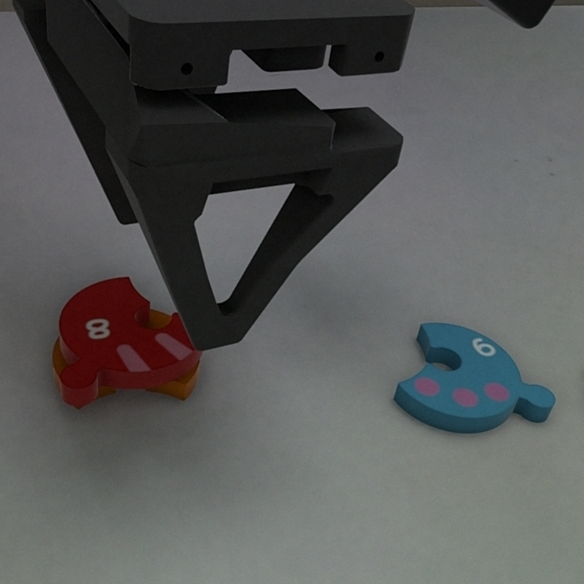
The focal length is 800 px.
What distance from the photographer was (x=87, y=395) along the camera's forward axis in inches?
9.81

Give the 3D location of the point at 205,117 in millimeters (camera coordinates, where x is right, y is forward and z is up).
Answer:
(-17, 161, 35)

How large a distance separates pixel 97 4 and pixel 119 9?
14 millimetres

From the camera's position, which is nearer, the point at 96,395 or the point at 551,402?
the point at 96,395

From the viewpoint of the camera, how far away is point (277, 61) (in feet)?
0.675

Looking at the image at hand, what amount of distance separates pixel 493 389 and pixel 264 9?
169 mm

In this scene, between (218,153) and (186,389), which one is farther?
(186,389)

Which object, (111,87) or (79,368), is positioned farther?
(79,368)

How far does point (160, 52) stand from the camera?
15.1 cm

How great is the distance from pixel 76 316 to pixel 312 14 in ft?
0.481

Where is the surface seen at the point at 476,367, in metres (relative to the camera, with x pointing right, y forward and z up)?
(0.067, 0.291, -0.027)

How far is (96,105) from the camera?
0.578 feet

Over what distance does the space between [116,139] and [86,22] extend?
3.3cm

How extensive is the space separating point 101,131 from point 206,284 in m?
0.075

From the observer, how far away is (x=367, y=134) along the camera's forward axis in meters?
0.190

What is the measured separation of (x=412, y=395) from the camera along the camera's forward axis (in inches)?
10.81

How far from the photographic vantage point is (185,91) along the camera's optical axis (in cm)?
17.0

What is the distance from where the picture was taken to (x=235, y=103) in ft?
0.583

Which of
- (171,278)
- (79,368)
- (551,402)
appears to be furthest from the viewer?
(551,402)

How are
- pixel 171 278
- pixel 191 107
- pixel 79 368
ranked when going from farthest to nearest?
1. pixel 79 368
2. pixel 171 278
3. pixel 191 107

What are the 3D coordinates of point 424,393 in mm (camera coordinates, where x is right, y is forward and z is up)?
(45, 276, -35)

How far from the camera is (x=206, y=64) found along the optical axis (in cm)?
15.7

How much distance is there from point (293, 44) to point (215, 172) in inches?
1.20
